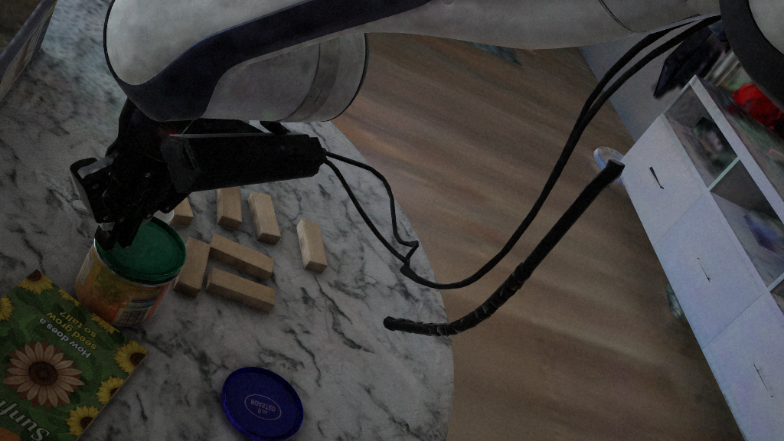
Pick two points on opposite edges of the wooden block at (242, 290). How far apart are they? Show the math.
Physical span: about 7.7 cm
Opposite edges: (207, 278), (274, 302)
Span in pixels = sqrt((274 - 207)^2 + (302 - 278)^2) = 71 px
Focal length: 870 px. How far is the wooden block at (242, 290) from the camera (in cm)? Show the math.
Distance from the camera = focal length * physical span / span in pixels = 870 * 7.7 / 71 = 94.4 cm
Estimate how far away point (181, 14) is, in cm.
49.3
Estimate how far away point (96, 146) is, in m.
1.009
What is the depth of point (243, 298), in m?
0.937
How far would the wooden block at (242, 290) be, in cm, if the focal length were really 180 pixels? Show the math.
Distance from the camera = focal length * physical span / span in pixels = 180 * 7.7 / 71 = 19.5 cm
